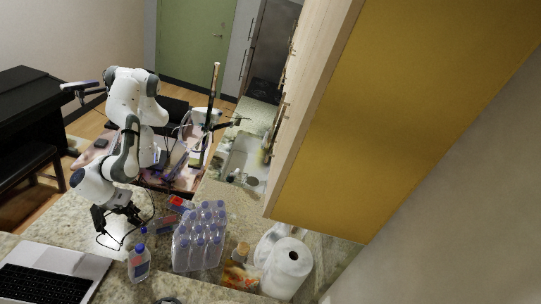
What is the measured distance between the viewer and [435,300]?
1.584 ft

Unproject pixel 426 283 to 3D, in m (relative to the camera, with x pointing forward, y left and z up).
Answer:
(0.514, -0.306, -0.259)

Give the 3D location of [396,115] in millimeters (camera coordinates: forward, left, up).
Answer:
(523, -251, 72)

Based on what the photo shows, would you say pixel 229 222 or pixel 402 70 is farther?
pixel 229 222

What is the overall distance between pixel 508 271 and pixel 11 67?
300.7cm

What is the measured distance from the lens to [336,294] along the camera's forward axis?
853 mm

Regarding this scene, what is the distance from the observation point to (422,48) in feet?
1.48

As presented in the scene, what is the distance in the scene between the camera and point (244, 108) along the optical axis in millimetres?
2461

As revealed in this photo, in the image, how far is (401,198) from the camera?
64.5cm

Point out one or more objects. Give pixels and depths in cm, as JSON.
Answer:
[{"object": "piano bench", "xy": [17, 163], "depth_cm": 175.6}, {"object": "cabinet door", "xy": [334, 46], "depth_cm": 46.1}, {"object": "upright water bottle", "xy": [144, 259], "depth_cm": 87.2}, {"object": "white vr headset", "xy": [196, 120], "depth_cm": 163.1}]

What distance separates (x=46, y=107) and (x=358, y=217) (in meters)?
2.32

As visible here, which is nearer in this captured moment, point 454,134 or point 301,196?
point 454,134

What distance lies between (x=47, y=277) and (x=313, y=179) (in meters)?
0.93

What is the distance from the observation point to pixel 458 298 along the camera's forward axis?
440 mm

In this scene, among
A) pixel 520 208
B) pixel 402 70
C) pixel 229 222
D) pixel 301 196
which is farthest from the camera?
pixel 229 222

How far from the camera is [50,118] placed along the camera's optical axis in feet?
7.64

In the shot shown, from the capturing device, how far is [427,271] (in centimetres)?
51.9

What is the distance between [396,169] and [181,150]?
61.61 inches
